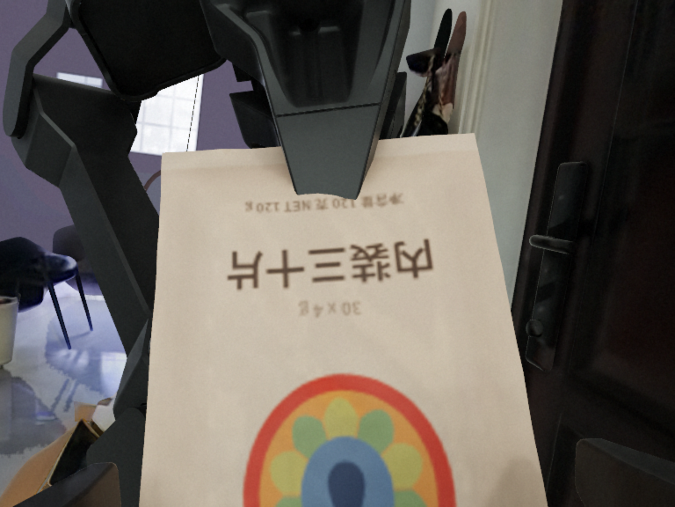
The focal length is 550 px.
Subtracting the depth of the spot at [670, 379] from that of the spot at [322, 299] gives -682 millimetres.
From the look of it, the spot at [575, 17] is 1141 millimetres from the camera.
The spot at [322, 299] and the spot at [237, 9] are 84 millimetres apart.
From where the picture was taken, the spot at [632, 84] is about 959 millimetres away.
